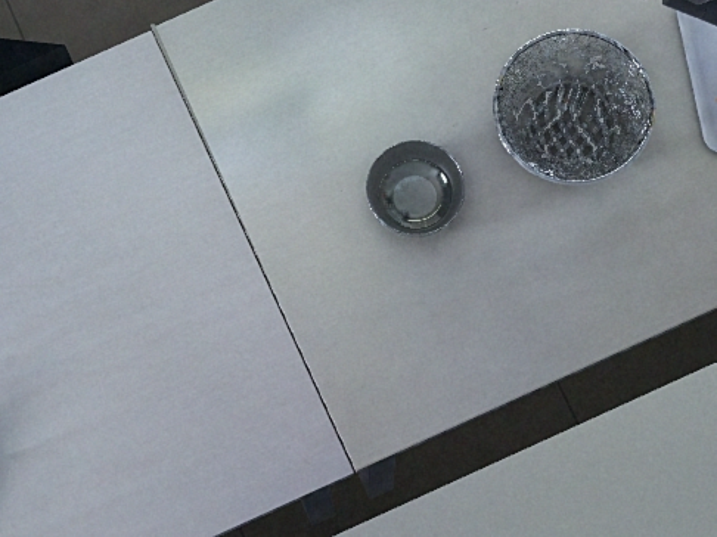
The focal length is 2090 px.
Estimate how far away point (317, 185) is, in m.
2.910
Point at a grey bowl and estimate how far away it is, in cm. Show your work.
Location: (402, 198)
Edges: (380, 223), (450, 153)
Apparent size = √((450 − 380)² + (223 − 153)²) = 99 px
True size ≈ 13.7 cm
Distance from the camera = focal length × true size / apparent size = 2090 × 13.7 / 99 = 289.2 cm
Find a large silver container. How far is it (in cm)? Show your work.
Location: (515, 62)
Edges: (492, 107), (654, 107)
Apparent size = 654 − 492 = 162 px
True size ≈ 21.8 cm
Distance from the camera = focal length × true size / apparent size = 2090 × 21.8 / 162 = 281.2 cm
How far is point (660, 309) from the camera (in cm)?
284.1
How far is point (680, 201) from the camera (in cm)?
287.2
